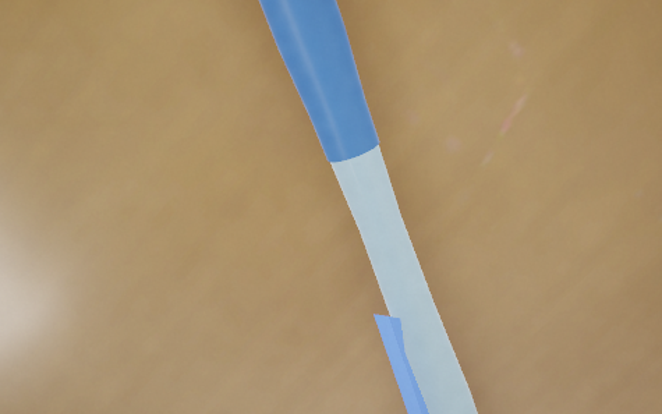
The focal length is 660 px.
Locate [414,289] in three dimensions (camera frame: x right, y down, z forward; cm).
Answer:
(1.5, 1.4, 11.5)

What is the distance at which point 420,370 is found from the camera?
0.12 metres

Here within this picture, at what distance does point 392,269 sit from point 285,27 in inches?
1.74

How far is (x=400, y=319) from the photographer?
0.12 metres

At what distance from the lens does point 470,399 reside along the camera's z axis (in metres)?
0.12

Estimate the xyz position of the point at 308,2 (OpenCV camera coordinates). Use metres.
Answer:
(-0.003, -0.031, 0.099)

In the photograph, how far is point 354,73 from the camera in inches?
4.12

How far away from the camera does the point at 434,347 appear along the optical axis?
0.386 feet

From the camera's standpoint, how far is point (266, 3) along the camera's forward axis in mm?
100

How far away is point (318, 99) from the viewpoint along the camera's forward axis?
104 millimetres

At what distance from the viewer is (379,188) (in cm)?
10.9

